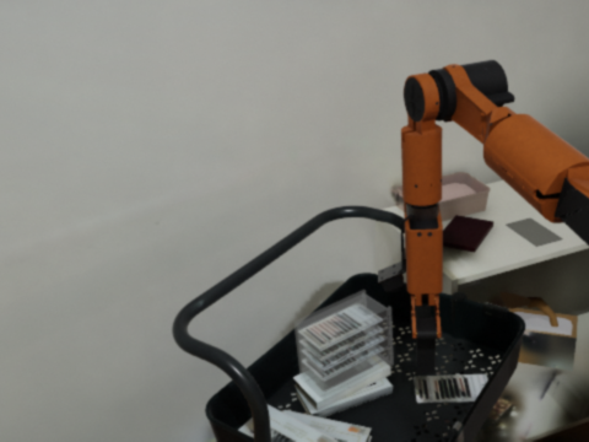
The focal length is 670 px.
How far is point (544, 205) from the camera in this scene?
54.4 centimetres

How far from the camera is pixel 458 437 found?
729 millimetres

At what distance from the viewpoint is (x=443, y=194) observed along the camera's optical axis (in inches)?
49.95

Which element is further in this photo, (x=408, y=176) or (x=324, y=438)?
(x=324, y=438)

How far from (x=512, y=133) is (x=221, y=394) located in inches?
18.48

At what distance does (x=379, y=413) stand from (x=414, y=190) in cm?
31.0

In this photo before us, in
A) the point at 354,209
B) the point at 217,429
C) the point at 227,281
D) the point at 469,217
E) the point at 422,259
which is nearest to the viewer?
the point at 422,259

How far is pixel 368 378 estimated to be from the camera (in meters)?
0.88

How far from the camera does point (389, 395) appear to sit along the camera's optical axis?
88.0 centimetres

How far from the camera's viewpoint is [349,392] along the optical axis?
2.842 feet

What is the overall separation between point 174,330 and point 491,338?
0.46 meters

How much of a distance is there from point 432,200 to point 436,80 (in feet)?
0.42

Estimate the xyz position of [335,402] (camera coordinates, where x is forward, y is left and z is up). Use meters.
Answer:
(0.860, -0.053, -0.234)

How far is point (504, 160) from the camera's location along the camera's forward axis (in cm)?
58.0

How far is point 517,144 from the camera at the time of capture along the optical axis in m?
0.57

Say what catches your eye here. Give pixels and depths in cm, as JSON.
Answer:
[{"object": "clear acrylic holder", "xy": [352, 354], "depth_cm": 84.0}, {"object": "white box", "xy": [304, 392], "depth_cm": 87.5}, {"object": "white label card", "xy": [450, 386], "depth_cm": 88.1}, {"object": "flat grey rectangle", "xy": [538, 230], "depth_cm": 117.2}, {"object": "dark red block", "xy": [463, 237], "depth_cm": 116.0}]

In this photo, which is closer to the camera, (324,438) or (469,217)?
(324,438)

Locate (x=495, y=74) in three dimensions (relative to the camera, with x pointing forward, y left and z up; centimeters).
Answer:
(68.8, -20.8, 15.2)
